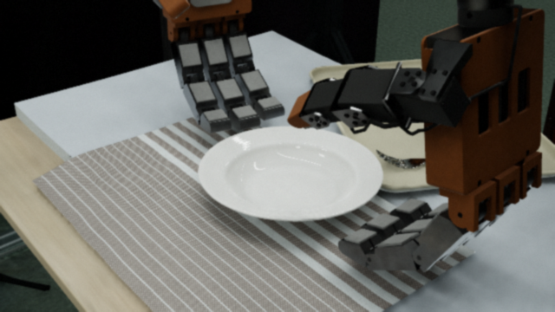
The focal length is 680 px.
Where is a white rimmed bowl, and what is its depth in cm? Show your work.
Location: (287, 179)
Edges: (198, 168), (383, 179)
Span in the image = √((383 - 198)² + (179 - 168)²) = 185 px
Actual span ≈ 21.1 cm
Distance from the camera = focal length × actual span / span in the image = 680 × 21.1 / 185 = 77.6 cm
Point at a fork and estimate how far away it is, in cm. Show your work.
Location: (415, 162)
Edges: (379, 157), (422, 165)
Span in the image = √((422 - 379)² + (165 - 157)²) = 44 px
Actual span ≈ 5.7 cm
Distance from the camera = focal length × actual span / span in the image = 680 × 5.7 / 44 = 88.1 cm
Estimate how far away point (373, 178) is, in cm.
77.4
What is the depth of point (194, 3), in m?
0.894
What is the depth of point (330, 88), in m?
0.552
